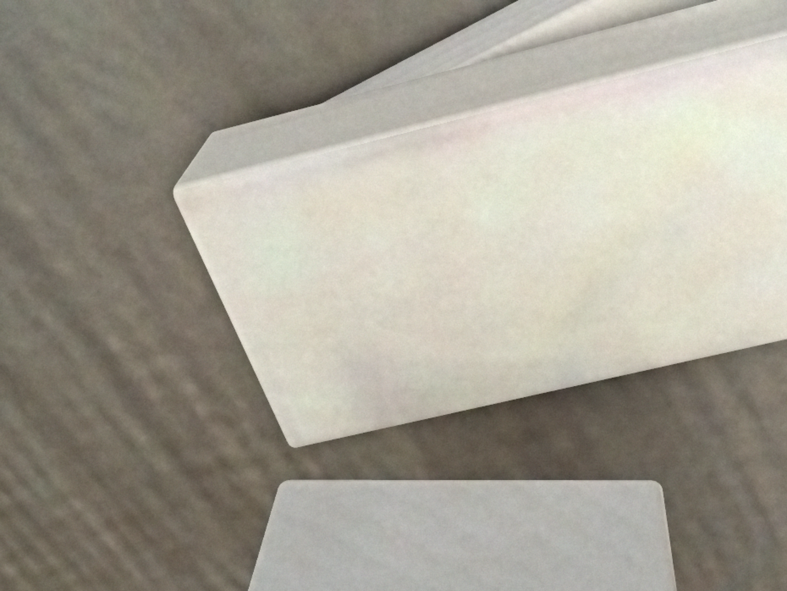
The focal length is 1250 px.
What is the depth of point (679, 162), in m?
0.107
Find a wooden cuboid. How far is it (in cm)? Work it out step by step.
Position in the image: (530, 238)
Endpoints: (504, 56), (577, 385)
Size in pixels = sqrt((577 - 504)**2 + (385 - 56)**2) = 337 px
Actual size ~ 3.1 cm
Depth = focal length * actual size / size in pixels = 1250 * 3.1 / 337 = 11.5 cm
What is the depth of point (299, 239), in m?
0.111
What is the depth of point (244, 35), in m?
0.133
